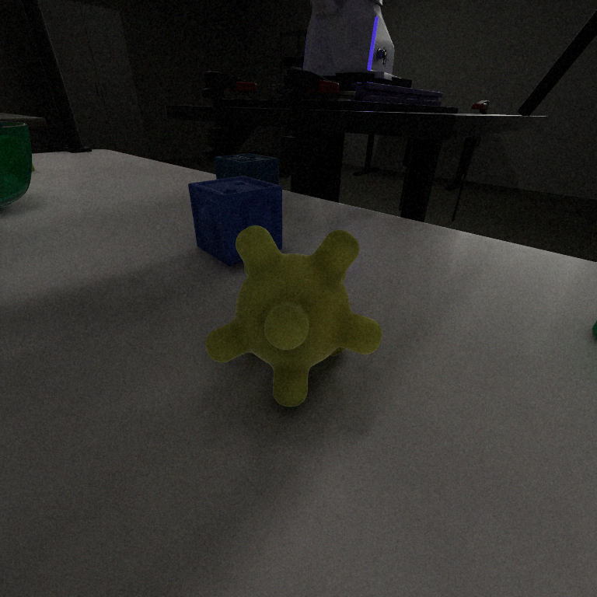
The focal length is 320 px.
From where the picture was taken, the yellow spiky toy at (292, 295) is about 11.4cm away.
Subtracting the depth of the spot at (548, 542) from that of the spot at (468, 373) gives 5.9cm.
In this image, the depth of the spot at (483, 462) is roughly 11.4cm.
The real-world distance between the yellow spiky toy at (292, 295) and the spot at (570, 315) is approximately 18.9cm.
Depth comparison of the spot at (539, 85) and the spot at (570, 315): the farther is the spot at (539, 85).
The camera depth at the spot at (401, 388) is 14.4cm.
The spot at (322, 444) has a depth from the camera of 11.9cm.
